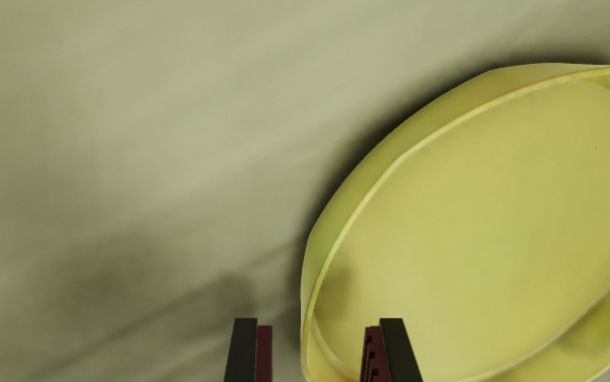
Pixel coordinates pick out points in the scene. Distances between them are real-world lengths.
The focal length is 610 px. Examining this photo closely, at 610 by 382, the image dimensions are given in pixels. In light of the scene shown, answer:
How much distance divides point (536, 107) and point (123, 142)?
0.09 m

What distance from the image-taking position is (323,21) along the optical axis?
11.3 cm

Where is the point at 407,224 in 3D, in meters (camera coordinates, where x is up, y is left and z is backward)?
(-0.008, -0.024, -0.143)

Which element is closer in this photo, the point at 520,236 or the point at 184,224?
the point at 184,224

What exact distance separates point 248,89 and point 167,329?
0.200 ft

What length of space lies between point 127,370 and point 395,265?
0.07 m

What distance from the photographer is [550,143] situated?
0.471 ft

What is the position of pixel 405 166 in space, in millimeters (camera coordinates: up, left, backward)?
(5, -22, -134)

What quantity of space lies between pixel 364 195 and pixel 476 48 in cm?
3.9

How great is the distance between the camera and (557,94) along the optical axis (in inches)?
5.38

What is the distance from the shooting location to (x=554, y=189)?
0.15 meters

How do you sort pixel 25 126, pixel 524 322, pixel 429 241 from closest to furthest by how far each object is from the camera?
pixel 25 126 < pixel 429 241 < pixel 524 322

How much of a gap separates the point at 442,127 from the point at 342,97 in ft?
0.07

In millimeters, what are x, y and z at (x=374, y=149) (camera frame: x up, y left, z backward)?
(9, -14, -127)

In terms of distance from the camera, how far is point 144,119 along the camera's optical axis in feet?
0.37

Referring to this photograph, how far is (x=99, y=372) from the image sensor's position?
14.0 cm

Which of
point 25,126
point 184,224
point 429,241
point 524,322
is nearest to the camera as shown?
point 25,126

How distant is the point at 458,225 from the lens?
148 mm

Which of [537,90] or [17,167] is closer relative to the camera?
[17,167]

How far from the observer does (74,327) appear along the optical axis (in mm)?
131

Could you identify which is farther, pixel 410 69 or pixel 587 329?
pixel 587 329

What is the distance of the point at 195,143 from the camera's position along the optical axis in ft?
0.39
